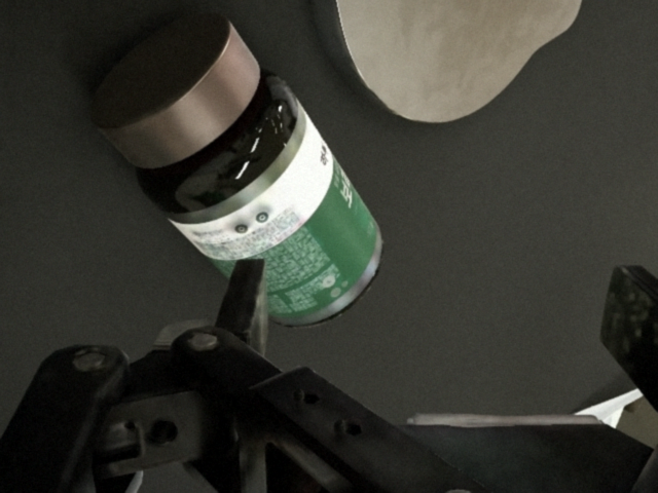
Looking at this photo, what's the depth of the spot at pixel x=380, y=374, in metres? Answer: 0.39 metres
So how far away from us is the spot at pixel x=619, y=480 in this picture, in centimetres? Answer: 9 centimetres
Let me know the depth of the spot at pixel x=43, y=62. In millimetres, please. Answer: 213 millimetres
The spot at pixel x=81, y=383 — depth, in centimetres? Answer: 10 centimetres
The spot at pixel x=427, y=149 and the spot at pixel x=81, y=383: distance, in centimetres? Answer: 27 centimetres
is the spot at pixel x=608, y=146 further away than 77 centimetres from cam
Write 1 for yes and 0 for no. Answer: 0
